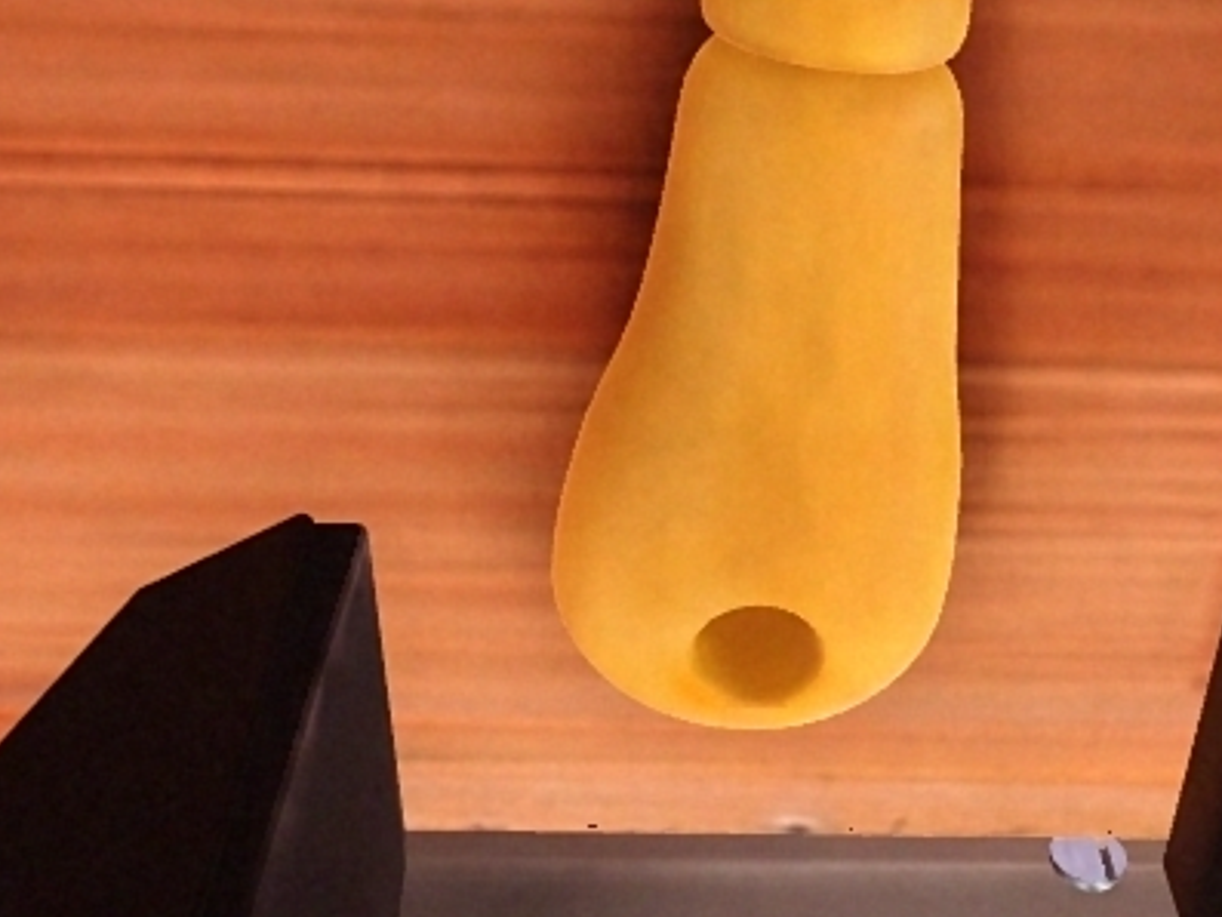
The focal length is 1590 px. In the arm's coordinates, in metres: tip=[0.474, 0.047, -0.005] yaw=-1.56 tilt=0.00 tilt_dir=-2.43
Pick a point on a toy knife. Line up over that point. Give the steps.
Toy knife: pixel (724, 423)
Going straight down, the gripper lands at: (785, 524)
Offset right in the picture ≈ -0.004 m
Offset up in the picture ≈ 0.006 m
Picture right, in the arm's axes = (cos(yaw), sin(yaw)) = (cos(-1.56), sin(-1.56)) = (0.011, -1.000)
Picture up, in the arm's axes = (-sin(yaw), cos(yaw)) = (1.000, 0.011)
Move = offset right × picture right + offset up × picture up = -0.004 × (0.011, -1.000) + 0.006 × (1.000, 0.011) = (0.006, 0.004) m
Target = tip + move = (0.474, 0.047) + (0.006, 0.004) = (0.480, 0.051) m
Distance to move = √(0.006² + 0.004²) = 0.007 m
Lined up before the move (within 0.02 m)? 0.007 < 0.02, so yes
